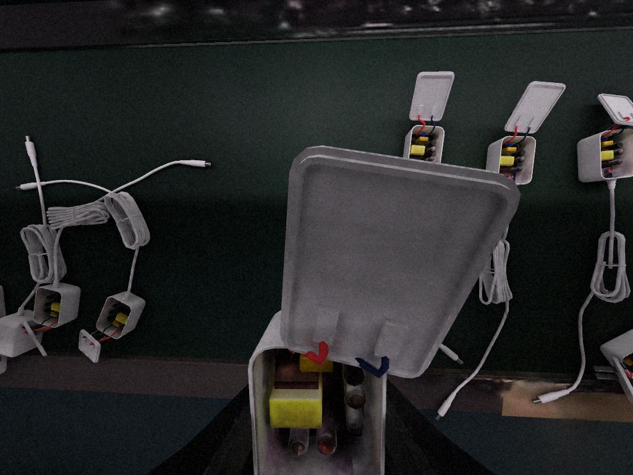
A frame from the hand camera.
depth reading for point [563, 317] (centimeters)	28.7
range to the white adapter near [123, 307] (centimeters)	31.4
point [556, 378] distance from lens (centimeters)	28.5
